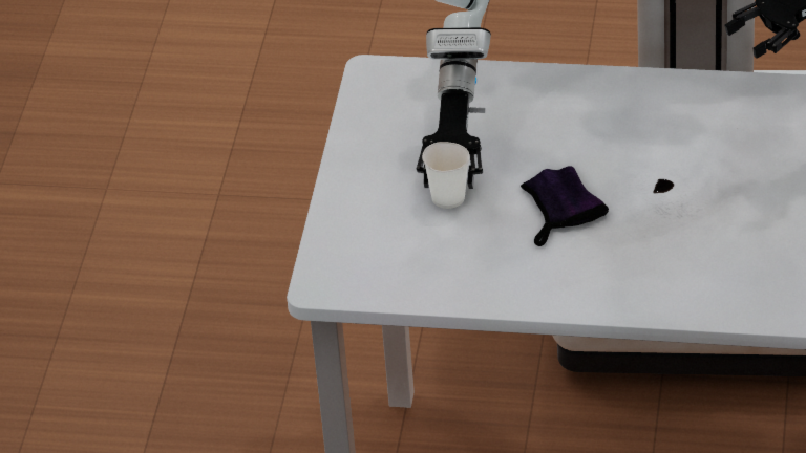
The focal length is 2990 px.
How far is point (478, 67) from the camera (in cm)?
479.4
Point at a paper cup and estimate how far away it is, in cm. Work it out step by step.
Location: (446, 193)
Opposite edges: (439, 206), (447, 141)
Apparent span = √((447 - 439)² + (206 - 141)²) = 65 px
Real span ≈ 9.9 cm
Distance from the camera = focal length · real span / apparent span = 2990 · 9.9 / 65 = 455.4 cm
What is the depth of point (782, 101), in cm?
468.6
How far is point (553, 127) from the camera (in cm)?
467.2
